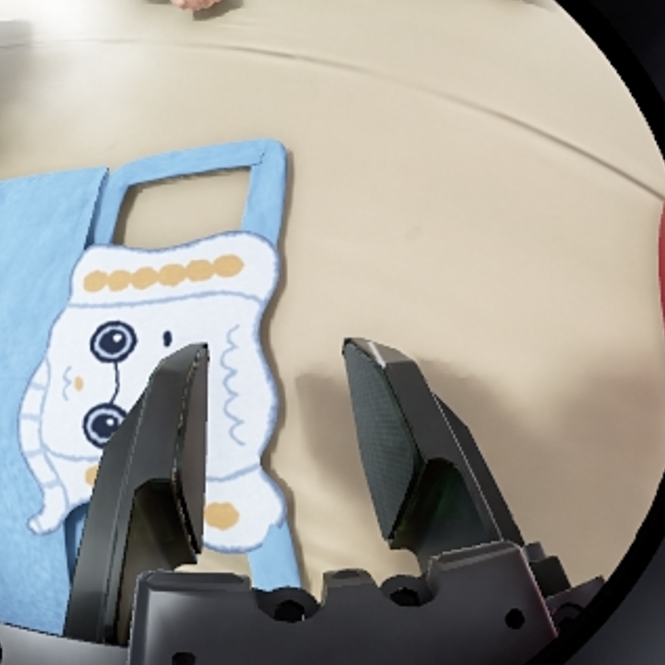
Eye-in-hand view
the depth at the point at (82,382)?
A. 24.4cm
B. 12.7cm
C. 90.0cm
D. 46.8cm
B
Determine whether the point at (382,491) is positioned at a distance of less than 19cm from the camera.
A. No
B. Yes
B
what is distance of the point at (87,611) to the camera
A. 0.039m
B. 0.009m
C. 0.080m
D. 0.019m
A
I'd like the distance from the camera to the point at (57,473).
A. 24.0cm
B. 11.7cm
B
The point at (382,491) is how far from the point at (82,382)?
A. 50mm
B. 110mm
B
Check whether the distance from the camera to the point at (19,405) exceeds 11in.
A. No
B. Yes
A
